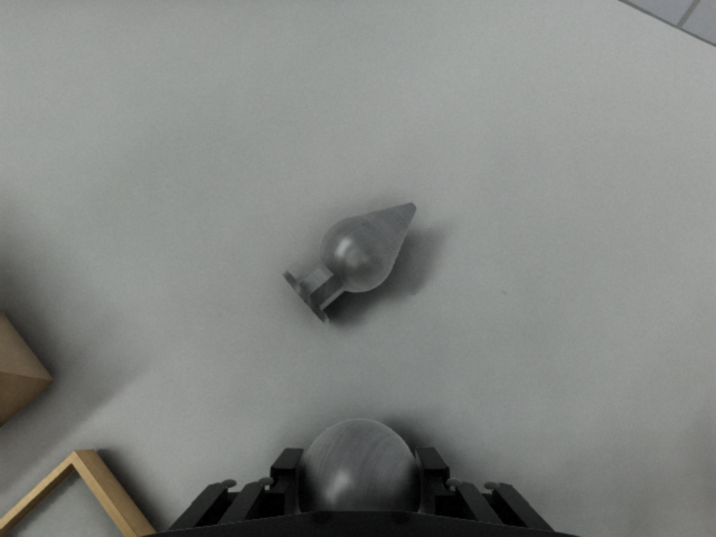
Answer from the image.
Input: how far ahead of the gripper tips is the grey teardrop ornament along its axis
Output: 0.7 centimetres.
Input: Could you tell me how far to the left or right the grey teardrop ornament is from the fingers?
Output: 0.3 centimetres left.
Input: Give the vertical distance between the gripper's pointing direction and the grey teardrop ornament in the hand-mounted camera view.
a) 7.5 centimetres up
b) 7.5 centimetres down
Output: a
